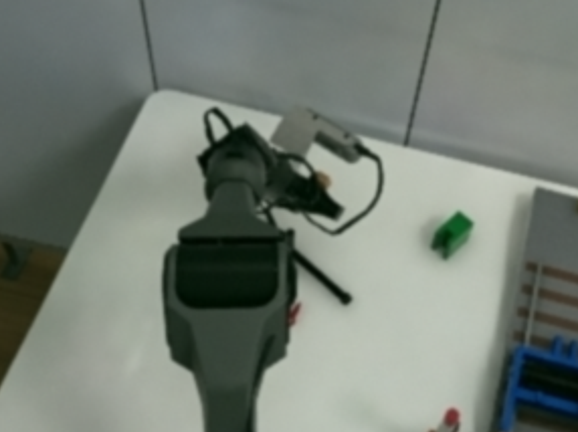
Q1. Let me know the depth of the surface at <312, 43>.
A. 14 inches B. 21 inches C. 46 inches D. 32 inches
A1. C.

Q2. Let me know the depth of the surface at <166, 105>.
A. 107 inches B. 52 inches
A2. B.

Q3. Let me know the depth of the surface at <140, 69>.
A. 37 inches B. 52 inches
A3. B.

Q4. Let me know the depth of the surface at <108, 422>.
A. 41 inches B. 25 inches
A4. A.

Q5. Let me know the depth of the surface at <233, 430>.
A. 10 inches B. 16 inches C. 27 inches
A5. C.

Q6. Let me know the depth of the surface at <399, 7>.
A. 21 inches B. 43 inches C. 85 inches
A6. B.

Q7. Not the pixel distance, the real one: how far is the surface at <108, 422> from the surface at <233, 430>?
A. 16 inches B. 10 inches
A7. A.

